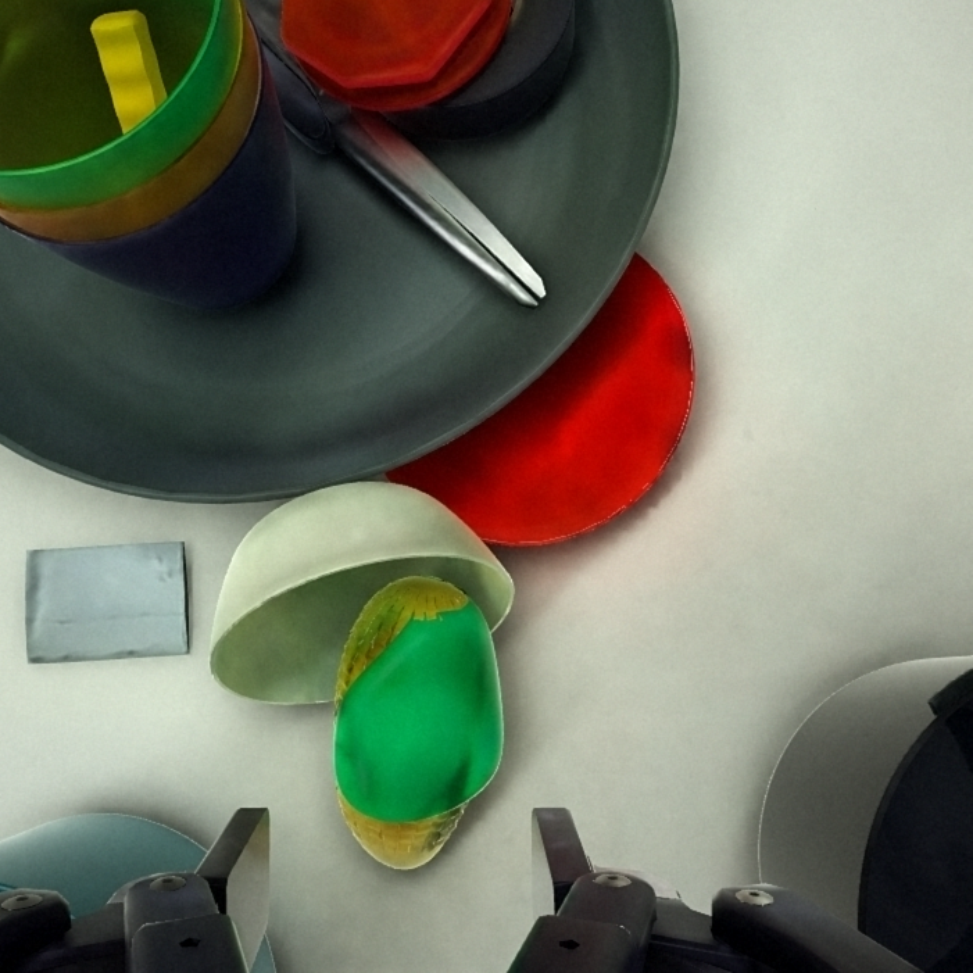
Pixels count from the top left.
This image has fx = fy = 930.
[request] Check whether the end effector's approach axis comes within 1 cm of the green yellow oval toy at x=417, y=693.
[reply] nope
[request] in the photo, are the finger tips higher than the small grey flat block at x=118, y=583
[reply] nope
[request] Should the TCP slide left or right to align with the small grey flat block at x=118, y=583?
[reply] left
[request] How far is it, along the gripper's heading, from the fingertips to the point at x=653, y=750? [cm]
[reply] 9.2
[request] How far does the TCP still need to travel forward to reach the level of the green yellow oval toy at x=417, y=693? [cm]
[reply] 5.3
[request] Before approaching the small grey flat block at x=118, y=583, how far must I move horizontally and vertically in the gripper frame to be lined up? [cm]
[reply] 9.3 to the left and 4.4 up
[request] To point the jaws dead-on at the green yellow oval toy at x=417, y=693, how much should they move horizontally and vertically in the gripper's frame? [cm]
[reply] 0.1 to the right and 2.1 up
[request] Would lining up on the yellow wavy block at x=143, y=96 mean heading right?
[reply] nope
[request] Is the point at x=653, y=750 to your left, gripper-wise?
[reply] nope
